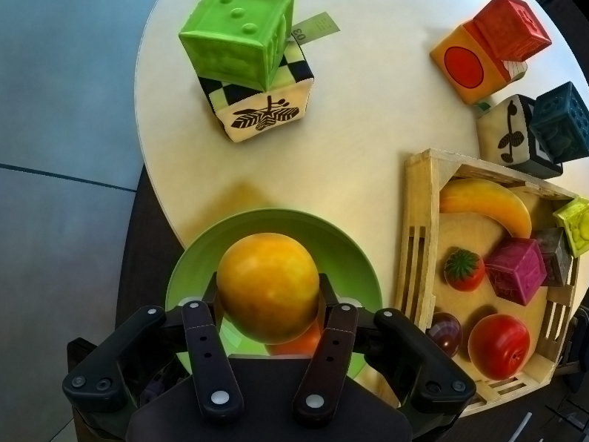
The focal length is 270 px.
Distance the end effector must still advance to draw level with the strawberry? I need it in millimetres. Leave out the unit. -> 45
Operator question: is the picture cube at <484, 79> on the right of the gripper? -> Yes
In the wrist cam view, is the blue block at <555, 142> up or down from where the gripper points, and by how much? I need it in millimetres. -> up: 124
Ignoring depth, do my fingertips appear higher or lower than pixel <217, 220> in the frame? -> Lower
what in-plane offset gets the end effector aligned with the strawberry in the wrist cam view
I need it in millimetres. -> right: 184, then down: 23
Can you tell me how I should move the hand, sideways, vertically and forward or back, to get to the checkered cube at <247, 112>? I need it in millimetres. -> left: 17, then up: 108, then forward: 60
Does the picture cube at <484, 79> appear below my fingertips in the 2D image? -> No
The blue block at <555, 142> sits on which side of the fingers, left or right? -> right
